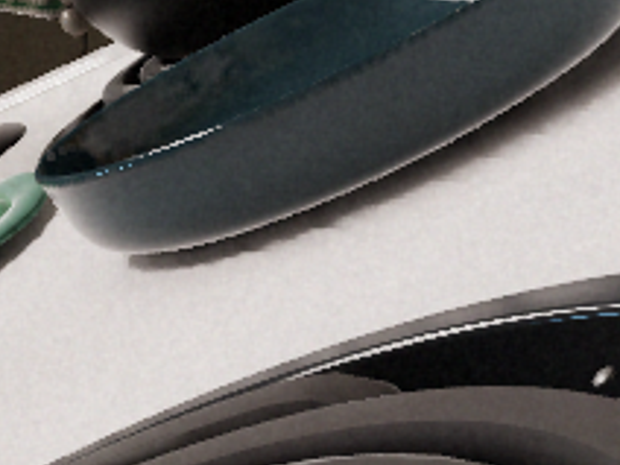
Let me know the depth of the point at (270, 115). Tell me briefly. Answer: It's 273mm away.
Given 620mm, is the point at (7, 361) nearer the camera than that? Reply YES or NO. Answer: YES.
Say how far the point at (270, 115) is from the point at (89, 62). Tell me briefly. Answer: Looks like 459mm.
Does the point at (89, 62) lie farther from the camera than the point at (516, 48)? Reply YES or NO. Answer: YES.
